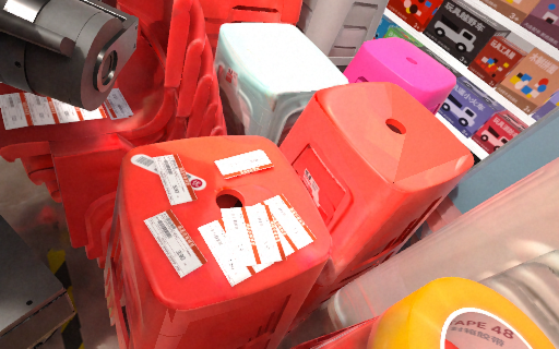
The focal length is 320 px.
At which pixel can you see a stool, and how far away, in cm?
(339, 116), 59.3 cm

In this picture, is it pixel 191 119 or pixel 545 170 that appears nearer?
pixel 545 170

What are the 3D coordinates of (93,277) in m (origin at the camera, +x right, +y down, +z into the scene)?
(-0.636, 0.353, 1.086)

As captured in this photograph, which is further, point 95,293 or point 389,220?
point 95,293

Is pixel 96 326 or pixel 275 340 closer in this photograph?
pixel 275 340

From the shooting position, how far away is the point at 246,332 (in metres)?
0.580

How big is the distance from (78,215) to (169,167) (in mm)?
294

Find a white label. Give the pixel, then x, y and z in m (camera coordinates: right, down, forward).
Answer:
[264, 241], at (-0.021, 0.095, 0.451)

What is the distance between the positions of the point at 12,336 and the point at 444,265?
2.654ft

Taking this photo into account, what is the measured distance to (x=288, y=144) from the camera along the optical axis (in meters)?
0.694

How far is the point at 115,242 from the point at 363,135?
0.494 metres

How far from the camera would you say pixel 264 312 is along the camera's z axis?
0.521 meters

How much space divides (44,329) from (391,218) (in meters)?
0.790

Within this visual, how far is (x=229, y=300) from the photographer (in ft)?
1.290

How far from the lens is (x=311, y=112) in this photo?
62.1 cm

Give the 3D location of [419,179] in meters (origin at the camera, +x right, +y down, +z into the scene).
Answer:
(0.239, 0.008, 0.542)

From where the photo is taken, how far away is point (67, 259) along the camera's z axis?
3.602 ft

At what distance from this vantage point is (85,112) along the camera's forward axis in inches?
23.63

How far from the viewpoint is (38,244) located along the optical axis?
1099 millimetres
